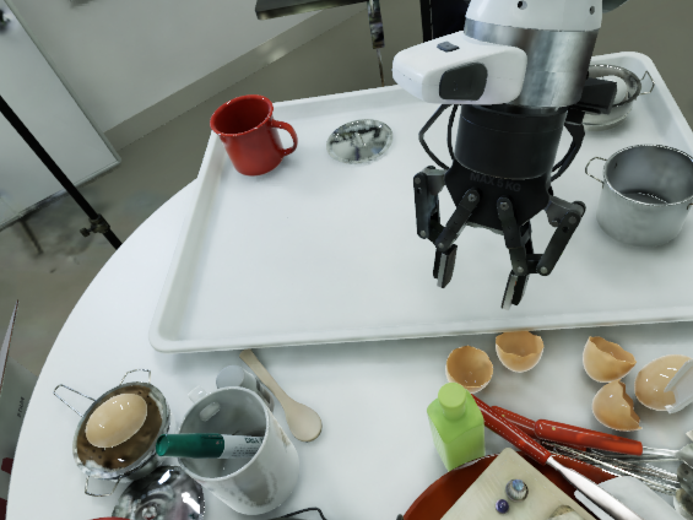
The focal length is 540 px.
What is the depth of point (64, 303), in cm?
174.1
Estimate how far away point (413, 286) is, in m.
0.618
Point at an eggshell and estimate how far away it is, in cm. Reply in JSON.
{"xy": [461, 366], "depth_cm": 54.1}
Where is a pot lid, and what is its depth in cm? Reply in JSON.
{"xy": [358, 141], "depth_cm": 79.3}
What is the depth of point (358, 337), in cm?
55.9
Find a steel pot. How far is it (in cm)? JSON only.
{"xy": [650, 189], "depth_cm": 63.3}
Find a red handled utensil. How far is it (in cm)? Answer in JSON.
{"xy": [621, 516], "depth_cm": 41.8}
